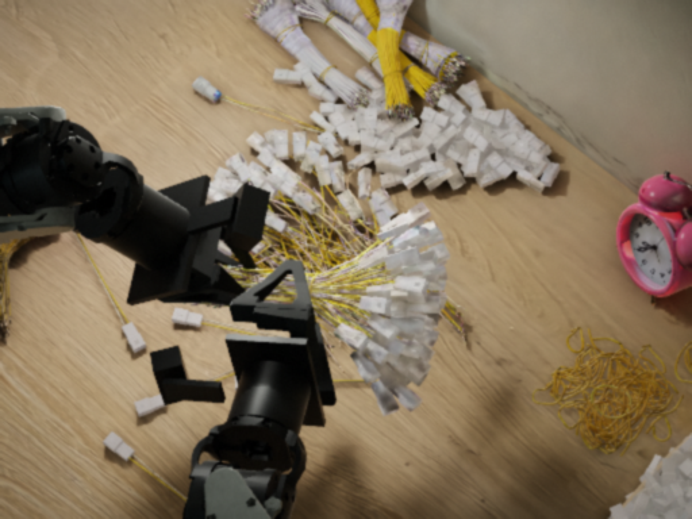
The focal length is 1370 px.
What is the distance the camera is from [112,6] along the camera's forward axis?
1.41 meters

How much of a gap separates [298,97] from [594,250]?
33.1 centimetres

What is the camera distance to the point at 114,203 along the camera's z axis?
3.577 ft

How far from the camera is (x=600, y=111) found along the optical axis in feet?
4.27

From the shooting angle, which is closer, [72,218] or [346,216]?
[72,218]

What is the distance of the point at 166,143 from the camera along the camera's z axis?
1.34 meters

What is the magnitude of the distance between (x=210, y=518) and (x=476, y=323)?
39.9cm

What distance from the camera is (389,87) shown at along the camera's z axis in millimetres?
1342

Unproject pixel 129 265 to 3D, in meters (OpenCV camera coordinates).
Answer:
(-0.204, 0.006, 1.284)

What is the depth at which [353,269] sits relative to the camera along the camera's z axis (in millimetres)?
1119

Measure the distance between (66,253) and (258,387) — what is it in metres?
0.32

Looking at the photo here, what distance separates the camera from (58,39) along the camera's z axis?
1.39 metres

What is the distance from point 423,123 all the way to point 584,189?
17.1 centimetres

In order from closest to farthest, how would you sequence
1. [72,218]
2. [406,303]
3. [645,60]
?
[72,218], [406,303], [645,60]

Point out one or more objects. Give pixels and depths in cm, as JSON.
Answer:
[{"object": "small white block", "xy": [320, 88], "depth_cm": 136.4}]

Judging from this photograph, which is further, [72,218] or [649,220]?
[649,220]

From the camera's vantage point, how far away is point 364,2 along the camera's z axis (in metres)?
1.38

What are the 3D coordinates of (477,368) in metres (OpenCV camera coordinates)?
(0.121, 0.100, 1.253)
